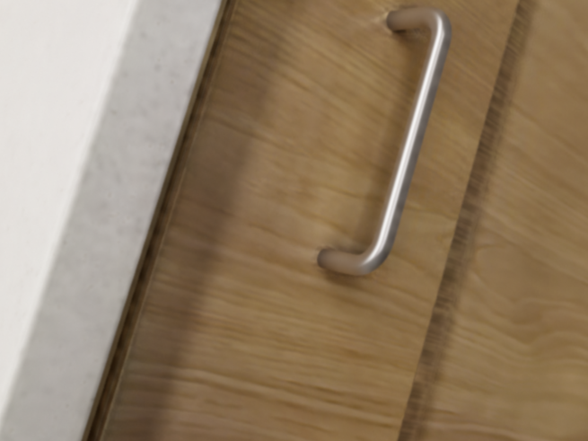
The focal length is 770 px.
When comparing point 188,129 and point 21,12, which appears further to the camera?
point 21,12

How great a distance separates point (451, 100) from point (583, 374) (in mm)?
209

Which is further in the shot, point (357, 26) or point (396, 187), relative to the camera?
point (357, 26)

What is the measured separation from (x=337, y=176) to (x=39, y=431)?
5.71 inches

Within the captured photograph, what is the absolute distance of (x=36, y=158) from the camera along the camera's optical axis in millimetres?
256

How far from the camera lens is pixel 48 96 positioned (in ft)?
0.86

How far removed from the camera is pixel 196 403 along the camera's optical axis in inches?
10.85

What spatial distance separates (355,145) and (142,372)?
0.12m

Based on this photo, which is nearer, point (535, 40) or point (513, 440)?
point (535, 40)

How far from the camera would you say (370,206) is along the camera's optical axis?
12.60 inches

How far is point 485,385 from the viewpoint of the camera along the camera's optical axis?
395mm

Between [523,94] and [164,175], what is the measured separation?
21.6 cm

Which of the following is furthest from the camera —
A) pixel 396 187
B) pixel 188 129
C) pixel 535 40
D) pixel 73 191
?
pixel 535 40

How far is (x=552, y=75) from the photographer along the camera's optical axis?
401 millimetres

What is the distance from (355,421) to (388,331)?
1.60 inches

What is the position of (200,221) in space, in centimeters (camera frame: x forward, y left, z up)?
(26.8, 3.2, 0.0)

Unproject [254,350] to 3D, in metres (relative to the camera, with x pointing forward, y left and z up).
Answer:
(0.290, 0.015, -0.049)

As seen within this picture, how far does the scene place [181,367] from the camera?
27.0 centimetres

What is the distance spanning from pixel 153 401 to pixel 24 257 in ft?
0.22

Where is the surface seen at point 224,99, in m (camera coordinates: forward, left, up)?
(0.269, 0.024, 0.042)

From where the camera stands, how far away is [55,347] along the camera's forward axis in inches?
9.08

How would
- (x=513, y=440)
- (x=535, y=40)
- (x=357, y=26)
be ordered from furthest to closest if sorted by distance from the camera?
(x=513, y=440) → (x=535, y=40) → (x=357, y=26)

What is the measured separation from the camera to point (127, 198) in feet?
0.79
